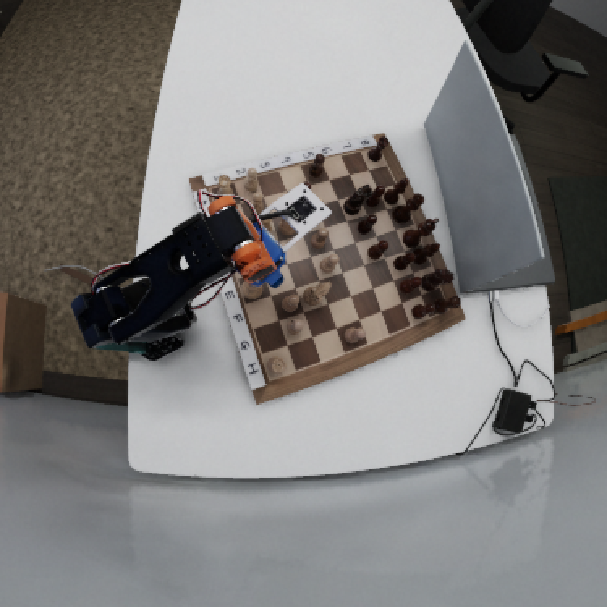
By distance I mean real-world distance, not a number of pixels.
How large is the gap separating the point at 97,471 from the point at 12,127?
1.681 metres

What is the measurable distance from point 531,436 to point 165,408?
69.0 centimetres

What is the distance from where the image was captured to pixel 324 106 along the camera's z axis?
0.636 m

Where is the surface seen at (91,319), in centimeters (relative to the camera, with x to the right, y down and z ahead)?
(-19.4, 2.1, 29.7)

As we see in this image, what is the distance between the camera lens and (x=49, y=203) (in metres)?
1.188

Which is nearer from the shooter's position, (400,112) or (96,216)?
(400,112)

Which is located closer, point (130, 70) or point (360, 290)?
point (360, 290)

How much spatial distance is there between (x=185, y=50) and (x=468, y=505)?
3.076 ft

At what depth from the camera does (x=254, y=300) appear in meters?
0.548

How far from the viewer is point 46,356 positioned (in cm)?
111.5

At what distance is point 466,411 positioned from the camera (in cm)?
59.4

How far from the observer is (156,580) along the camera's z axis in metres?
0.236

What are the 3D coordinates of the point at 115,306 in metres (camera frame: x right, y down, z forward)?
(-0.164, 0.007, 0.292)

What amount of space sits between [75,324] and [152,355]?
893 mm

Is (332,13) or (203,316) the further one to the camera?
(332,13)

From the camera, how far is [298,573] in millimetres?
273

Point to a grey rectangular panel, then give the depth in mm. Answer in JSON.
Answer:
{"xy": [484, 256], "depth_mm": 516}

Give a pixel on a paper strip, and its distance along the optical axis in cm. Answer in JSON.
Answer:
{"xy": [248, 356], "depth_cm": 53.2}

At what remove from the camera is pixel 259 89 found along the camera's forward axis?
0.618 m
